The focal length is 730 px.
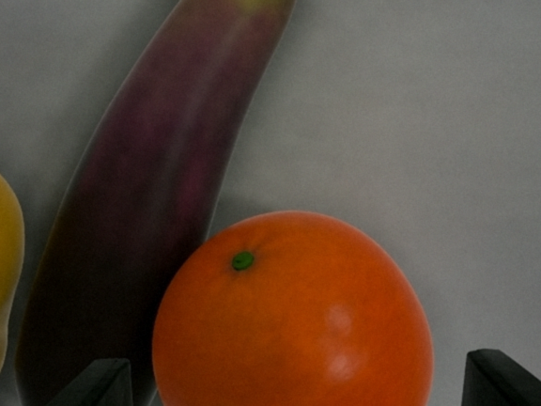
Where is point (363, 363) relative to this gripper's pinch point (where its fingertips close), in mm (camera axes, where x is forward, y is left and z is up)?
(49, -17, -5)

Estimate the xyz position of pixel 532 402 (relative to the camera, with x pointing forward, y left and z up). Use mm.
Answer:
(95, -34, -26)

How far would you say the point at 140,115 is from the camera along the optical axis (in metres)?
0.200

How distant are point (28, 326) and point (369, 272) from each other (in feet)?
0.331

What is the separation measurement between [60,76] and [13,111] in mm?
20

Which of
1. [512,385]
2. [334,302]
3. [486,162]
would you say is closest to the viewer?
[512,385]

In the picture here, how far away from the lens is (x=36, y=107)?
0.795 feet

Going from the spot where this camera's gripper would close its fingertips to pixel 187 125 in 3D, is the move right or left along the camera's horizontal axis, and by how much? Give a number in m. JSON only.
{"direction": "left", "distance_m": 0.027}

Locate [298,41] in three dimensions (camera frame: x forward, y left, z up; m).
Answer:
(0.229, -0.009, 0.051)

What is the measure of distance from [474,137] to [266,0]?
7.8cm

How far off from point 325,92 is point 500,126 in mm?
55

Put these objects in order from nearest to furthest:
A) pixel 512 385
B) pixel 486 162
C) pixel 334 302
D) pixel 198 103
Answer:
pixel 512 385 < pixel 334 302 < pixel 198 103 < pixel 486 162

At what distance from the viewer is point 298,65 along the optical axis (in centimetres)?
23.0

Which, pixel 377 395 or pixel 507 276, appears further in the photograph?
pixel 507 276

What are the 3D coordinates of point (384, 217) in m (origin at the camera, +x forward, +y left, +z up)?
(0.234, -0.037, -0.005)

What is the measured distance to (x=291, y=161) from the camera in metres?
0.235

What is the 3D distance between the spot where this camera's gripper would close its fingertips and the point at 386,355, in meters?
0.058

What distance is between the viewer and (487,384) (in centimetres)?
10.3

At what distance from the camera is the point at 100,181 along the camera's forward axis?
20.2cm

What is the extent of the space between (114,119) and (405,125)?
0.089 m

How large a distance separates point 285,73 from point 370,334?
0.096 meters

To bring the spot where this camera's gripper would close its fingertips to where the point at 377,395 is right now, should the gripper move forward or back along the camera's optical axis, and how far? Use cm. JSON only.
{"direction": "forward", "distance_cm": 5.1}

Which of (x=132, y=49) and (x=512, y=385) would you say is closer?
(x=512, y=385)

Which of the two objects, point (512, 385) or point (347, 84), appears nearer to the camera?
point (512, 385)

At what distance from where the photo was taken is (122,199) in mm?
199

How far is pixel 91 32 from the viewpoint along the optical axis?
9.31 inches

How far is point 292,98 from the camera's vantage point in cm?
23.2
